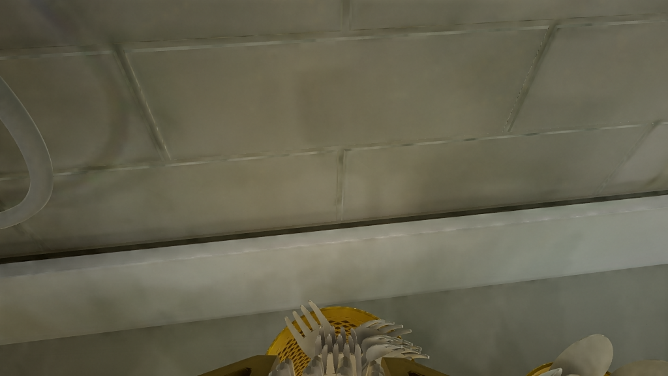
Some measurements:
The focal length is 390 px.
### What two moves in the plane perpendicular to the gripper's axis would put the TCP in line with the pale grey cable?
Left by 11.6 centimeters and up by 2.4 centimeters

### How much does the wrist need to advance for the fingertips to be even with the pale grey cable?
7.8 centimeters

